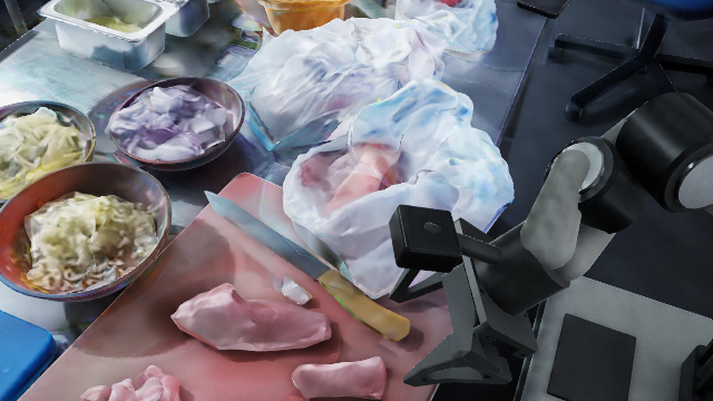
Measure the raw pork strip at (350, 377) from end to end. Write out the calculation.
Physical size ~ 8.7 cm
Edge pixels: (291, 377), (386, 377)
Size in pixels = 386 - 291 = 95 px
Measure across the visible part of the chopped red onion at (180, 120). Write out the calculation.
Physical size ~ 14.8 cm
Edge pixels: (107, 135), (226, 112)
Size in pixels = sqrt((226 - 107)**2 + (135 - 112)**2) = 121 px
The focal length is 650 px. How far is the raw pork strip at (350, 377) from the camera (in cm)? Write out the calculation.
Distance from the camera = focal length * physical size / size in pixels = 650 * 8.7 / 95 = 59.5 cm
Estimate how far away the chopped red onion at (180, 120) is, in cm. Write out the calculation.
Distance from the camera = focal length * physical size / size in pixels = 650 * 14.8 / 121 = 79.5 cm
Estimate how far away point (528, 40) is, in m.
1.026
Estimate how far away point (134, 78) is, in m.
0.930
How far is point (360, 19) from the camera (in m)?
0.879
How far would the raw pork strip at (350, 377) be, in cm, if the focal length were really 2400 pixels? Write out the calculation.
Distance from the camera = focal length * physical size / size in pixels = 2400 * 8.7 / 95 = 219.8 cm
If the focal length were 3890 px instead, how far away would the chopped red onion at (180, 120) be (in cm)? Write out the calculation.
Distance from the camera = focal length * physical size / size in pixels = 3890 * 14.8 / 121 = 475.8 cm
